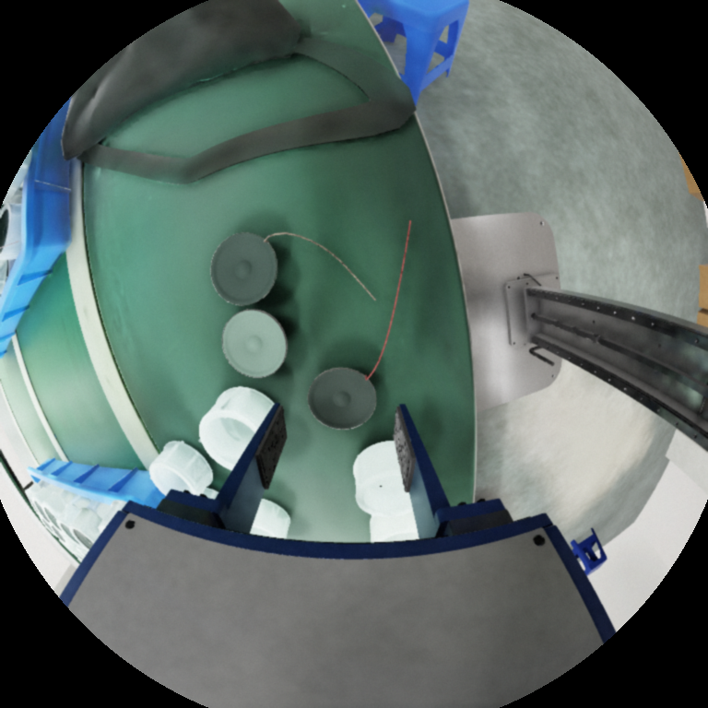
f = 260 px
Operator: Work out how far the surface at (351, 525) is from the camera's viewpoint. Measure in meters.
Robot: Estimated at 0.269 m.
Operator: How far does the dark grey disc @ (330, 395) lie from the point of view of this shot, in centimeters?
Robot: 19.6 cm from the camera.
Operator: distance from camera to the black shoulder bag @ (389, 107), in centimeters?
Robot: Looks like 13.8 cm.
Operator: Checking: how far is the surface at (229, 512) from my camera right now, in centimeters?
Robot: Approximately 8.0 cm.
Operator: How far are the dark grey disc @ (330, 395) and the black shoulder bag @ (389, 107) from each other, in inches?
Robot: About 9.1 in.
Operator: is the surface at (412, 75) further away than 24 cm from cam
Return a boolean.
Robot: True
